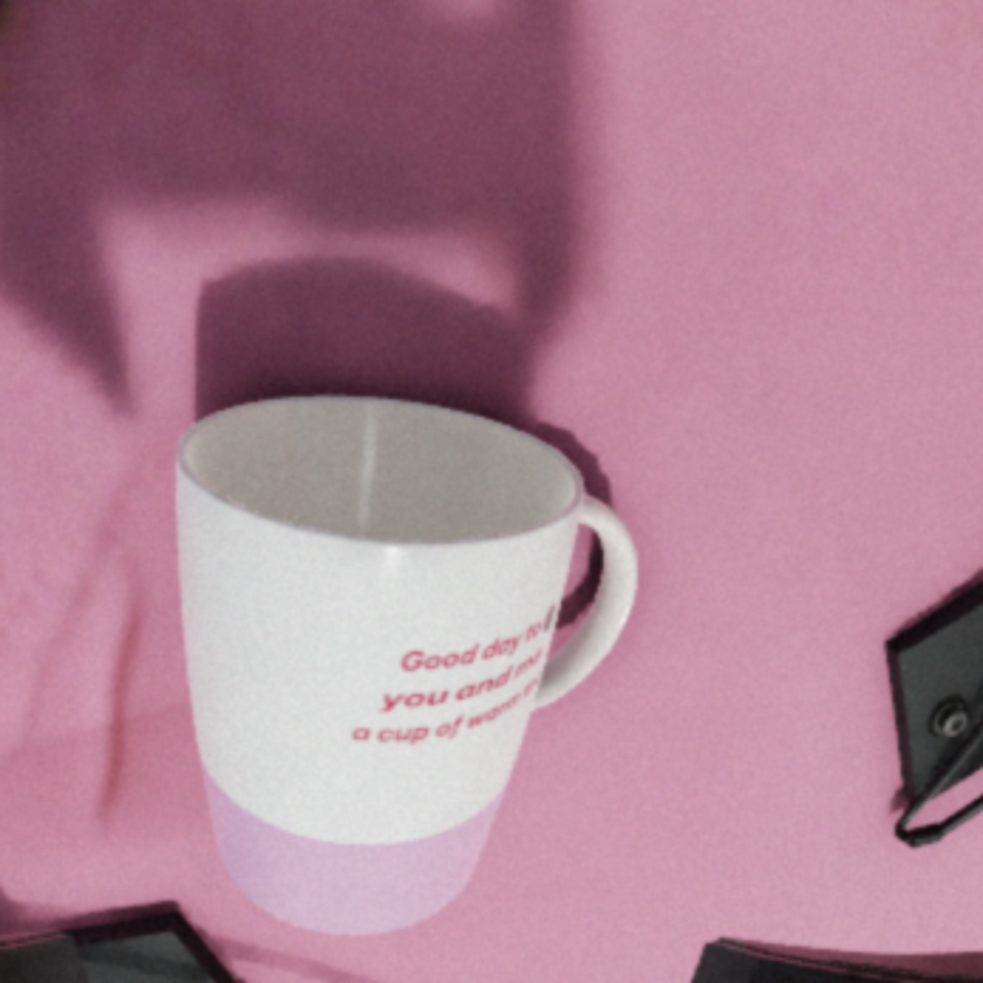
**Question:** How much should the end effector move right or left, up or down, and forward or back to get to the point at (211, 335)? Give it in centimeters.
**Answer:** Left 4.7 centimeters; up 6.6 centimeters; forward 12.6 centimeters

**Question:** Side offset from my fingertips to the point at (511, 72)? Give it in centimeters.
**Answer:** Right 2.9 centimeters

**Question:** Range to the point at (511, 72)? Give it in centimeters.
**Answer:** About 19.2 centimeters

